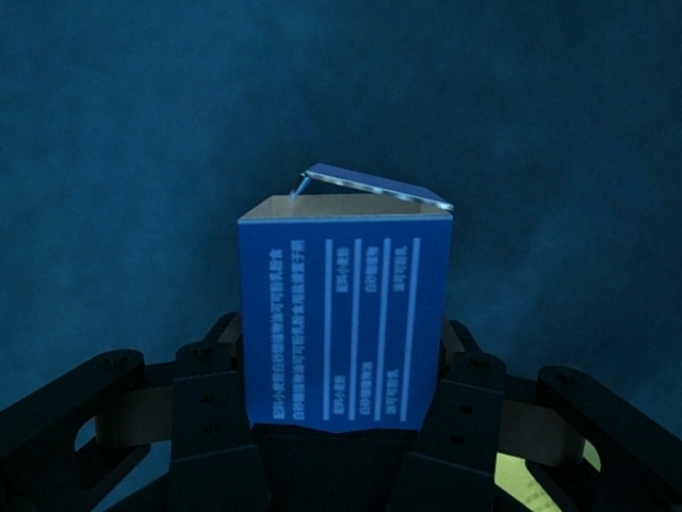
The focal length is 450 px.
1. Which of the spot at x=22, y=429 or the spot at x=327, y=275 is the shorter distance from the camera?
The spot at x=22, y=429
2. In the actual world, the spot at x=270, y=323 is how far from the spot at x=327, y=275 in metres?
0.019 m
3. Checking: how far is the spot at x=426, y=356 from the spot at x=405, y=381 in metres?
0.009 m
4. The spot at x=637, y=462 or the spot at x=270, y=396, farther from camera?
The spot at x=270, y=396
5. What depth does the camera see the spot at x=270, y=323 at in metres?
0.114 m
6. Please estimate how far the spot at x=22, y=429 lies from the spot at x=270, y=396. (Unit: metres)
0.055 m
7. Could you estimate how far the spot at x=426, y=356 is from the camera in metres?
0.115 m
8. In this picture, how far from the camera is the spot at x=405, y=381 in metres?
0.117 m
